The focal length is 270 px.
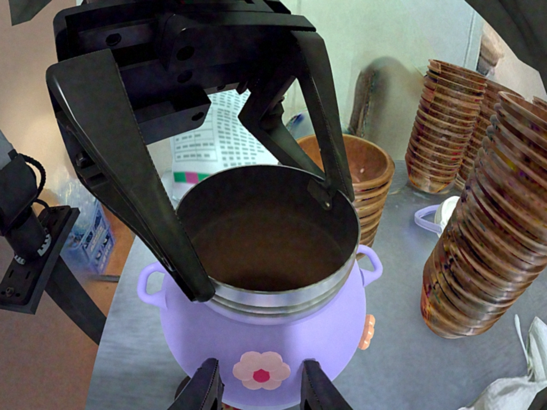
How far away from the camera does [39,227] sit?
29.4 centimetres

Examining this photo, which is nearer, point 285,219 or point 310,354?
point 310,354

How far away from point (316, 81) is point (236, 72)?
1.74 inches

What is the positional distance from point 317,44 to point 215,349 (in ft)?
0.417

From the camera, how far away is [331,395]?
0.208ft

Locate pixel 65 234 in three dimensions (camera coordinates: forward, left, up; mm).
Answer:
(350, 333, -48)

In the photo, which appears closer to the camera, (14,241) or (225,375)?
(225,375)

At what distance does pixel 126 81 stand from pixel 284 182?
0.082 m

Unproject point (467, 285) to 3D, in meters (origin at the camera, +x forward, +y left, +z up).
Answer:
(0.187, -0.167, -0.070)

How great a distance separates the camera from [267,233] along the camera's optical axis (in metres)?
0.171

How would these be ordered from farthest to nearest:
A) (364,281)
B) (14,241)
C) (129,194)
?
(14,241)
(364,281)
(129,194)

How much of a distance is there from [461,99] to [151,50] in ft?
1.466

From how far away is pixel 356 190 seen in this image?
234 millimetres

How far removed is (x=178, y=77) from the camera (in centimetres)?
10.3

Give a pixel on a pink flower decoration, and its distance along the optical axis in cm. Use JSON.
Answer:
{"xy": [268, 377], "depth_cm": 7.8}

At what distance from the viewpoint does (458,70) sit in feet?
1.061

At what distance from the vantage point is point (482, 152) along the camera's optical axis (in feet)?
0.598

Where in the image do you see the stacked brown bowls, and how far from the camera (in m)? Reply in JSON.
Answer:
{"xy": [440, 65], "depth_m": 0.344}

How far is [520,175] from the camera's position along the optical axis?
0.435ft
